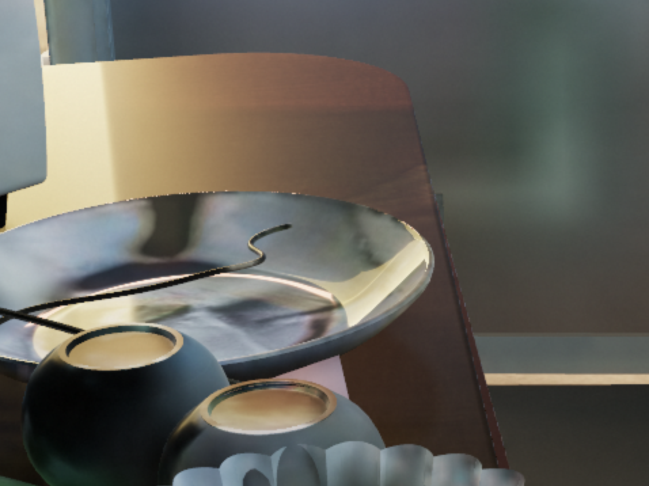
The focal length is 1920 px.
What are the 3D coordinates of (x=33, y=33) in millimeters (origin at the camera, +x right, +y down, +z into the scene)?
(-148, -107, 970)

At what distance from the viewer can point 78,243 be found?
0.91 meters

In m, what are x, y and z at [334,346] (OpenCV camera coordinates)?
(0.004, 0.041, 0.754)

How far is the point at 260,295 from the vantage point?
0.87 m

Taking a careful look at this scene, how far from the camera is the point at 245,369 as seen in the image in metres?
0.74

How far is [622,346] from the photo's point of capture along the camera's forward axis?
269.0cm

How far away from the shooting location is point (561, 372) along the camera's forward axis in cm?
271.5

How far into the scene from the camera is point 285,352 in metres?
0.74

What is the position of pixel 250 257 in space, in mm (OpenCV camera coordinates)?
(-35, 7, 908)

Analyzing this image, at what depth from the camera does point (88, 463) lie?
2.162 feet

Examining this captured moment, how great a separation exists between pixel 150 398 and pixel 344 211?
26.4 centimetres

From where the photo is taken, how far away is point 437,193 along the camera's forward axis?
8.757ft

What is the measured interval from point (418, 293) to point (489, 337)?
1.93 metres

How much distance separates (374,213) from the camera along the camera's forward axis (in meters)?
0.89
